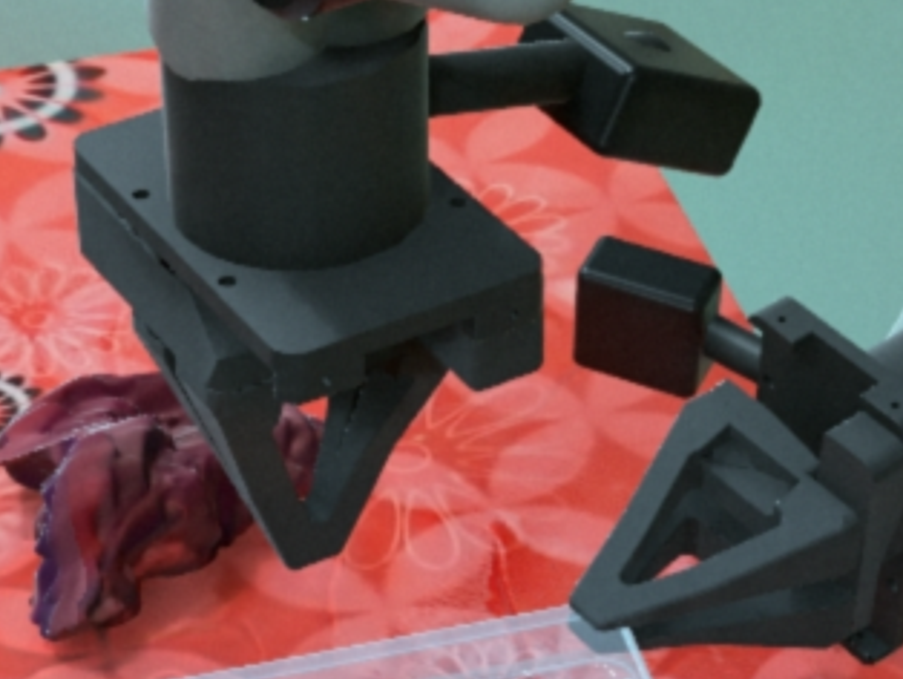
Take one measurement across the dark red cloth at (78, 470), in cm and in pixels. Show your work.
Actual size ≈ 7.6 cm
Endpoints: (34, 402), (148, 578)
Size in pixels = sqrt((148 - 34)^2 + (578 - 402)^2) = 210 px
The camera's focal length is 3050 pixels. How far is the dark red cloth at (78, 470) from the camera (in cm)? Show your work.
Distance = focal length * actual size / size in pixels = 3050 * 7.6 / 210 = 110.4 cm
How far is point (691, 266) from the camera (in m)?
0.954
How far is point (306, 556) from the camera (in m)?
0.717
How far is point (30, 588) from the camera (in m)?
1.043
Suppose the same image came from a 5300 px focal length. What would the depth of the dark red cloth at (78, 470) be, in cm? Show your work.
Distance = focal length * actual size / size in pixels = 5300 * 7.6 / 210 = 191.8 cm
